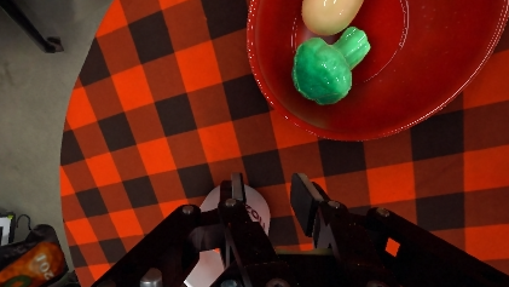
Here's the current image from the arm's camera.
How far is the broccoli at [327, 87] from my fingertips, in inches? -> 4
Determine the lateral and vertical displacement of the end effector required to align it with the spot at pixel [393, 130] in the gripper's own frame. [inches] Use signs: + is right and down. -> +4, -1
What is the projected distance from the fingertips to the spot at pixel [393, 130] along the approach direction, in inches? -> 2
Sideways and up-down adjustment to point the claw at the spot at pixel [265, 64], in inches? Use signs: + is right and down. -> +0, -3
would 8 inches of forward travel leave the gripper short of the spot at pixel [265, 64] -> nope
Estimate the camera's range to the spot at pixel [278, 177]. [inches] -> 12
